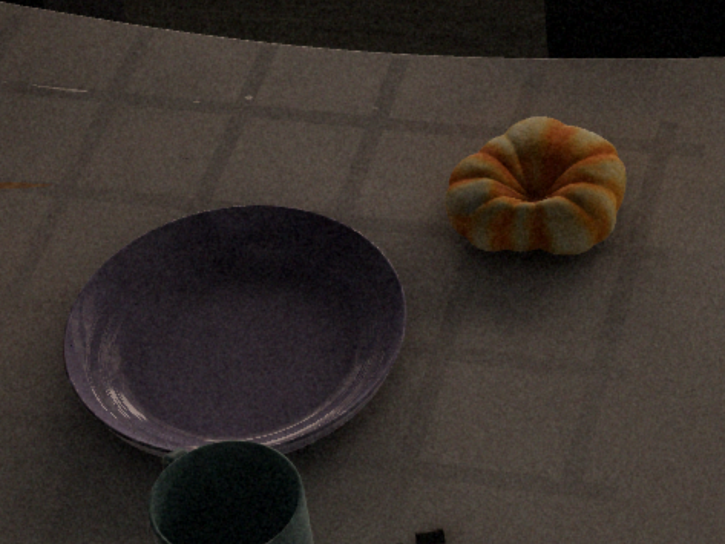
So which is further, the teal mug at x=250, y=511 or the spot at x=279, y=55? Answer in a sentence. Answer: Looking at the teal mug at x=250, y=511 and the spot at x=279, y=55, the one further back is the spot at x=279, y=55.
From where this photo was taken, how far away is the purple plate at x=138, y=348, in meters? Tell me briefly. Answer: The purple plate at x=138, y=348 sits 1.46 metres from the camera.
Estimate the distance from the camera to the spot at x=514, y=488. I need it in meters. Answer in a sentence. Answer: In this image, the depth of the spot at x=514, y=488 is roughly 1.36 metres.
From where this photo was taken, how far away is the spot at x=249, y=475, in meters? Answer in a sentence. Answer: In camera coordinates, the spot at x=249, y=475 has a depth of 1.30 metres.
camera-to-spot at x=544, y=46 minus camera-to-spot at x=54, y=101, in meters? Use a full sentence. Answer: The distance from the camera to the spot at x=544, y=46 minus the distance to the spot at x=54, y=101 comes out to 1.06 metres.
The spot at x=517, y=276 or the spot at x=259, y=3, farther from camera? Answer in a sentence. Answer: Of the pair the spot at x=517, y=276 and the spot at x=259, y=3, the one farther out is the spot at x=259, y=3.
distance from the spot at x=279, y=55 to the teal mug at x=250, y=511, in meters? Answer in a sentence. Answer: The actual distance between the spot at x=279, y=55 and the teal mug at x=250, y=511 is close to 0.42 metres.
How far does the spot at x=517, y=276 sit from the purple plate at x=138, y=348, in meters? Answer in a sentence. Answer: From the purple plate at x=138, y=348 to the spot at x=517, y=276 it is 0.22 metres.
